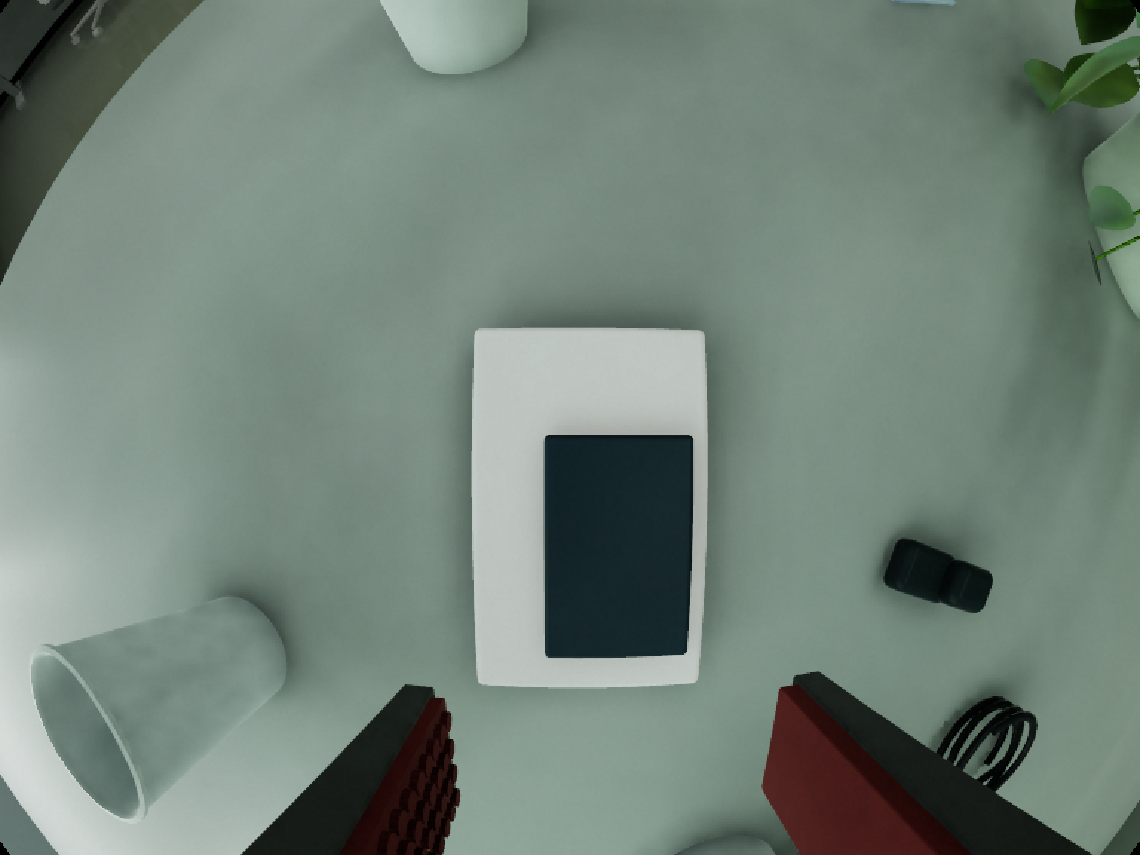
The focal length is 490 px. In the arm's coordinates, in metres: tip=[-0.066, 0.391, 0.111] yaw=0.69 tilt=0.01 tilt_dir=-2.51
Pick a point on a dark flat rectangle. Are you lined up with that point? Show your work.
Dark flat rectangle: at (643, 595)
Spot straight below the gripper: (598, 626)
Error right in the image ≈ 0.013 m
Error up in the image ≈ 0.009 m
Image right, in the arm's axes = (cos(yaw), sin(yaw)) = (cos(0.69), sin(0.69)) = (0.771, 0.637)
Image up, in the arm's axes = (-sin(yaw), cos(yaw)) = (-0.637, 0.771)
Move = error right * image right + error up * image up = 0.013 * (0.771, 0.637) + 0.009 * (-0.637, 0.771) = (0.004, 0.015) m
New position = tip + move = (-0.066, 0.391) + (0.004, 0.015) = (-0.062, 0.406) m
Distance to move = sqrt(0.004^2 + 0.015^2) = 0.016 m
Lined up (within 0.02 m)? 0.016 < 0.02, so yes
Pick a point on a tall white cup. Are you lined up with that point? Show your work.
Tall white cup: at (208, 661)
Spot straight below the gripper: (598, 626)
Error right in the image ≈ -0.121 m
Error up in the image ≈ -0.021 m
Image right, in the arm's axes = (cos(yaw), sin(yaw)) = (cos(0.69), sin(0.69)) = (0.771, 0.637)
Image up, in the arm's axes = (-sin(yaw), cos(yaw)) = (-0.637, 0.771)
Move = error right * image right + error up * image up = -0.121 * (0.771, 0.637) + (-0.021) * (-0.637, 0.771) = (-0.080, -0.093) m
New position = tip + move = (-0.066, 0.391) + (-0.080, -0.093) = (-0.146, 0.298) m
Distance to move = sqrt((-0.080)^2 + (-0.093)^2) = 0.123 m
Lined up (within 0.02 m)? 0.123 >= 0.02, so no
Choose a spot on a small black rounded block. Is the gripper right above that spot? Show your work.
Small black rounded block: at (924, 567)
Spot straight below the gripper: (598, 626)
Error right in the image ≈ 0.122 m
Error up in the image ≈ 0.005 m
Image right, in the arm's axes = (cos(yaw), sin(yaw)) = (cos(0.69), sin(0.69)) = (0.771, 0.637)
Image up, in the arm's axes = (-sin(yaw), cos(yaw)) = (-0.637, 0.771)
Move = error right * image right + error up * image up = 0.122 * (0.771, 0.637) + 0.005 * (-0.637, 0.771) = (0.091, 0.082) m
New position = tip + move = (-0.066, 0.391) + (0.091, 0.082) = (0.025, 0.473) m
Distance to move = sqrt(0.091^2 + 0.082^2) = 0.122 m
Lined up (within 0.02 m)? 0.122 >= 0.02, so no
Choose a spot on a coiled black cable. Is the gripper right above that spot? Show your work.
Coiled black cable: at (1014, 711)
Spot straight below the gripper: (598, 626)
Error right in the image ≈ 0.198 m
Error up in the image ≈ -0.076 m
Image right, in the arm's axes = (cos(yaw), sin(yaw)) = (cos(0.69), sin(0.69)) = (0.771, 0.637)
Image up, in the arm's axes = (-sin(yaw), cos(yaw)) = (-0.637, 0.771)
Move = error right * image right + error up * image up = 0.198 * (0.771, 0.637) + (-0.076) * (-0.637, 0.771) = (0.201, 0.068) m
New position = tip + move = (-0.066, 0.391) + (0.201, 0.068) = (0.135, 0.459) m
Distance to move = sqrt(0.201^2 + 0.068^2) = 0.212 m
Lined up (within 0.02 m)? 0.212 >= 0.02, so no
